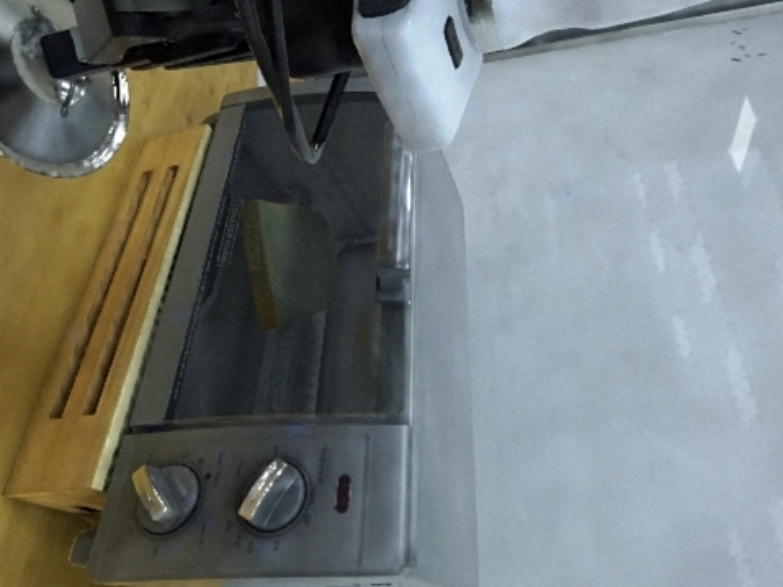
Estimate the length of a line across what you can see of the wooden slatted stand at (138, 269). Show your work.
Physical span ~ 29.9 cm
Edges: (50, 507), (191, 127)
Span in the image = sqrt((191 - 50)**2 + (507 - 127)**2) = 405 px
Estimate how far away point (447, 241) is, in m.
0.555
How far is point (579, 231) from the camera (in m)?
0.748
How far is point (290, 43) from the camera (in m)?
0.257
